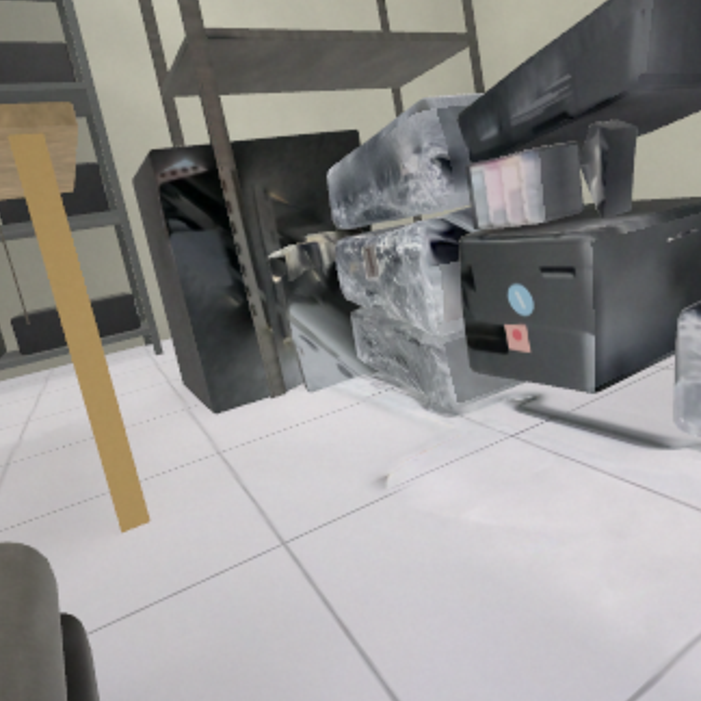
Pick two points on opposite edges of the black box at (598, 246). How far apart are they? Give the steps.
Physical size: about 34.3 cm
Opposite edges: (586, 392), (609, 121)
Apparent size = sqrt((609 - 586)^2 + (392 - 121)^2) = 272 px
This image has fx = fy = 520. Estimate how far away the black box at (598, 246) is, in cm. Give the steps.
Distance = focal length * physical size / apparent size = 520 * 34.3 / 272 = 65.6 cm
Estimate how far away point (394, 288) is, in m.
1.00
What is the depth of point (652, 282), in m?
0.72
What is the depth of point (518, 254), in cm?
75.1
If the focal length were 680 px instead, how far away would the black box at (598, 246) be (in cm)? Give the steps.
Distance = focal length * physical size / apparent size = 680 * 34.3 / 272 = 85.7 cm
